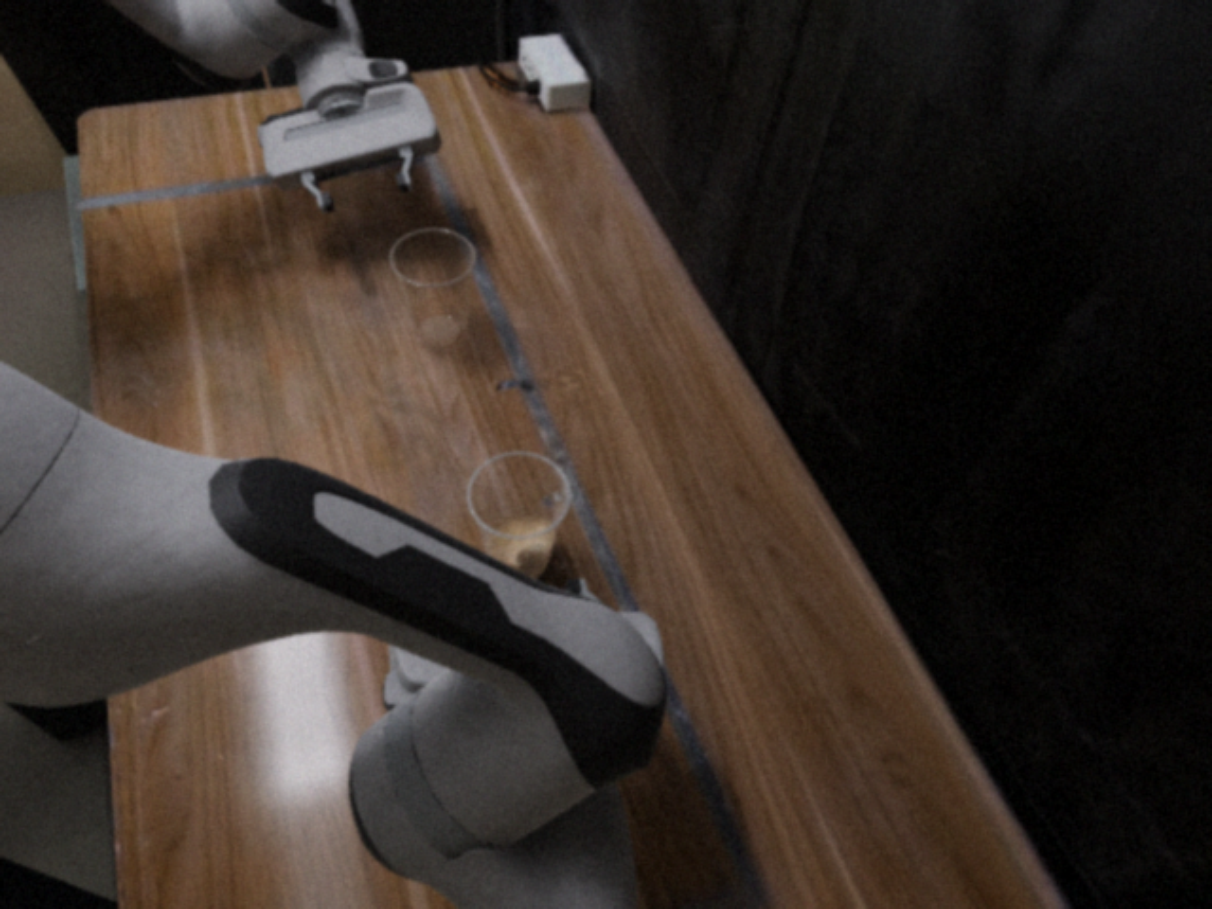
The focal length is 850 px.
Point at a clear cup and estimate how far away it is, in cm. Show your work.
Location: (544, 493)
Endpoints: (467, 489), (558, 525)
Size in the image = √((558 − 467)² + (525 − 489)²) = 98 px
Real size ≈ 9.0 cm
Distance = focal length × real size / size in the image = 850 × 9.0 / 98 = 78.1 cm
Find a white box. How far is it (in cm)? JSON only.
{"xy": [557, 71], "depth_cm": 131.6}
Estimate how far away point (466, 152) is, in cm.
125.5
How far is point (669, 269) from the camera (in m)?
1.148
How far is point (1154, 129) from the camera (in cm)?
53.2
